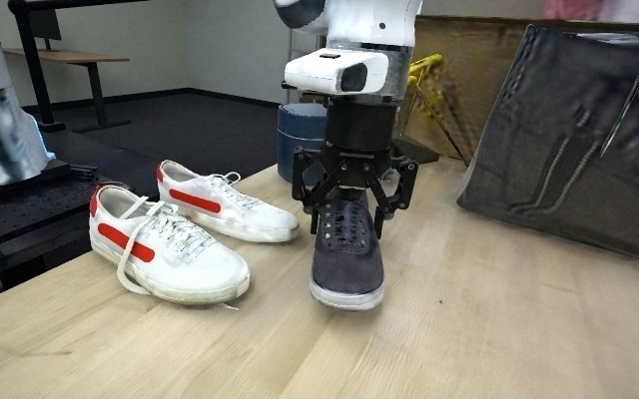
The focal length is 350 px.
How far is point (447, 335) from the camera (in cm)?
36.7
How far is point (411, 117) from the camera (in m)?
0.952
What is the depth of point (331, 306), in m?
0.325
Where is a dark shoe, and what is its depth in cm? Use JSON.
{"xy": [337, 276], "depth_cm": 33.7}
